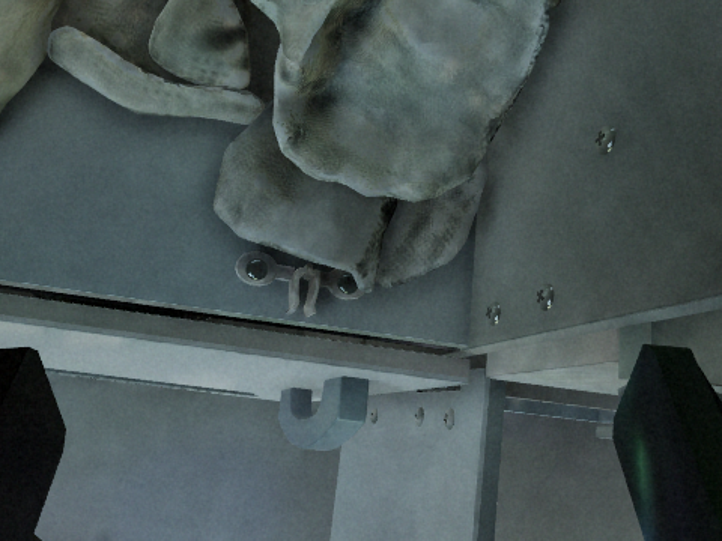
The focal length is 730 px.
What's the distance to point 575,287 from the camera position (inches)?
7.8
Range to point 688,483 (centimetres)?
9.1
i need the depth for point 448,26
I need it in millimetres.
230
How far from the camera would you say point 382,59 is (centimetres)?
23.1
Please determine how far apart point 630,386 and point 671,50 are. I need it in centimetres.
10.1
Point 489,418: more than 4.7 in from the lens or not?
yes
